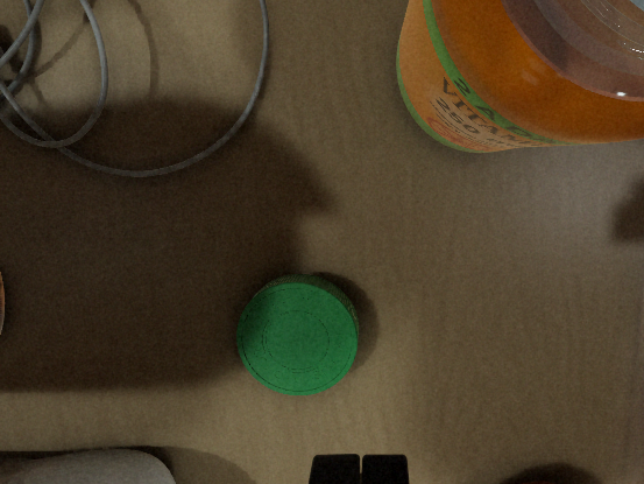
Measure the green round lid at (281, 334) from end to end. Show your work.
Real size ≈ 6.9 cm
Edges: (236, 334), (358, 334)
Size in the image = 358 - 236 = 122 px
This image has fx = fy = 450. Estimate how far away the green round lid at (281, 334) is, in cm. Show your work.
Distance from the camera = focal length · real size / size in the image = 450 · 6.9 / 122 = 25.5 cm
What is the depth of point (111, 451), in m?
0.286
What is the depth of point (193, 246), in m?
0.263
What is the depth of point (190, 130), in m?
0.248
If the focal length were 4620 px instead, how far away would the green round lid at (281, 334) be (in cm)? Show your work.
Distance from the camera = focal length · real size / size in the image = 4620 · 6.9 / 122 = 261.3 cm
